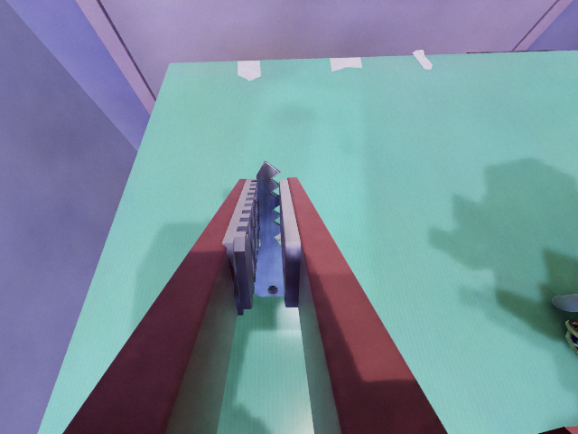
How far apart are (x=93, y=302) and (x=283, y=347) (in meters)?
0.161

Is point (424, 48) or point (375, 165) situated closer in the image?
point (375, 165)

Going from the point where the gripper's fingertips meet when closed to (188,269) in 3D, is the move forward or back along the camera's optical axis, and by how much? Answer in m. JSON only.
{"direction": "back", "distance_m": 0.047}

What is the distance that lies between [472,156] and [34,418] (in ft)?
2.478

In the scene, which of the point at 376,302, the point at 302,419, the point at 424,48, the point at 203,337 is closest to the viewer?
the point at 203,337

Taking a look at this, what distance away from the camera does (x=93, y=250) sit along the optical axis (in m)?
0.458

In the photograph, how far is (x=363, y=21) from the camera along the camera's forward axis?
466mm

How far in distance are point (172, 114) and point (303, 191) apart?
0.288m

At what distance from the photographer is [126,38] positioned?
0.408m

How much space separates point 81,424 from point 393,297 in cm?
19.6

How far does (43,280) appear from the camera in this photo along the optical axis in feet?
1.137

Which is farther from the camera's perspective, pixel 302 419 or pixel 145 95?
pixel 145 95

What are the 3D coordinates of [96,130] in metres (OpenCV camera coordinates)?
(-0.515, -0.228, 0.505)

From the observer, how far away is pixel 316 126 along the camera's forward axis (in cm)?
26.2

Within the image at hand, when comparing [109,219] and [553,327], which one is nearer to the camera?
[553,327]

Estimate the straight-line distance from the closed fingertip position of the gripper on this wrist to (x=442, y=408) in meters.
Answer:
0.187

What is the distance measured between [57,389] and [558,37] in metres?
1.157

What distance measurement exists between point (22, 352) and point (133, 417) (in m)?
0.554

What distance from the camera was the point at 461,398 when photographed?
14.8cm

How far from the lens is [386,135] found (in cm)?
25.9

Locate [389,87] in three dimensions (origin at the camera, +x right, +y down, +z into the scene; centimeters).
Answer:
(14.1, -18.6, 30.2)

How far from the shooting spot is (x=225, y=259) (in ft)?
0.116

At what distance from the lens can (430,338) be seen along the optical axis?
0.163m

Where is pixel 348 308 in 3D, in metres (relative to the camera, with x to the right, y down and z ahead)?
(0.007, 0.011, 0.026)

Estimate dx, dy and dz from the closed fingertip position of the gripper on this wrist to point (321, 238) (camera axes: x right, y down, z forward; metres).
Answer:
(0.014, 0.009, -0.039)

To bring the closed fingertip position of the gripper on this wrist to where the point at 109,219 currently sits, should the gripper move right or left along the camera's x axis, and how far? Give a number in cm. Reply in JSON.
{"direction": "left", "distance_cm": 48.1}

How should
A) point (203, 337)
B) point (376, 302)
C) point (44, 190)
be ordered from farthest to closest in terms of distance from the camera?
point (44, 190)
point (376, 302)
point (203, 337)
